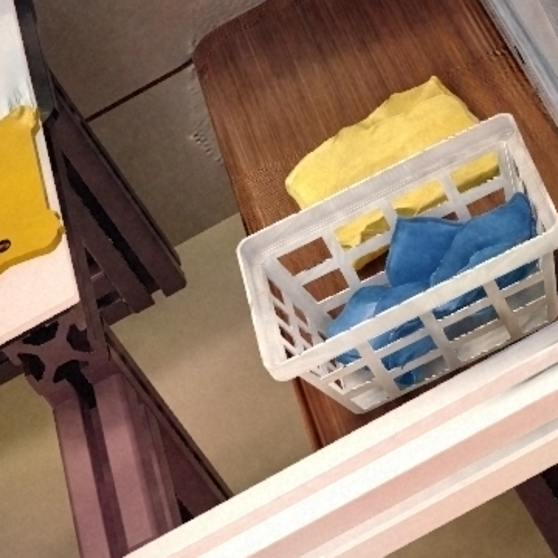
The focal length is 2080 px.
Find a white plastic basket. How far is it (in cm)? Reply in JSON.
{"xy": [411, 174], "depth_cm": 99.3}
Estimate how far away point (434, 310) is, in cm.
93.6
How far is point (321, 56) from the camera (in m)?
1.211
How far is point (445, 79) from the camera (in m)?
1.139
